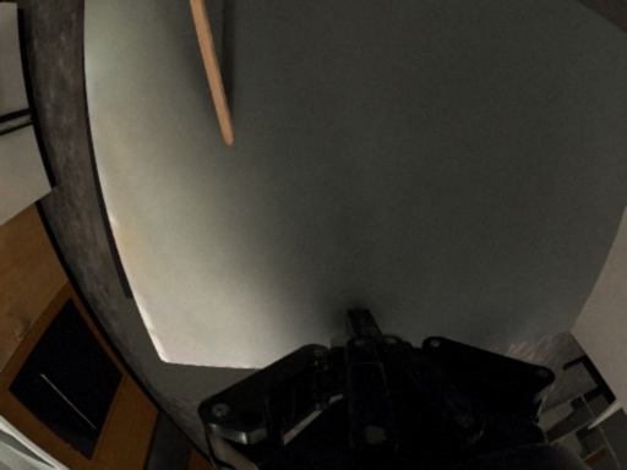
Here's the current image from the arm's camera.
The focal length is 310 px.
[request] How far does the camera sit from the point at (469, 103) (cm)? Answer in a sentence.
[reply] I'd estimate 11.5cm.
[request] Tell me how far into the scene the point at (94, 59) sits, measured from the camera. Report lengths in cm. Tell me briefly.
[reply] About 9.6cm.
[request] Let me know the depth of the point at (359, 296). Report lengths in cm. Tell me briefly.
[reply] 16.1cm.
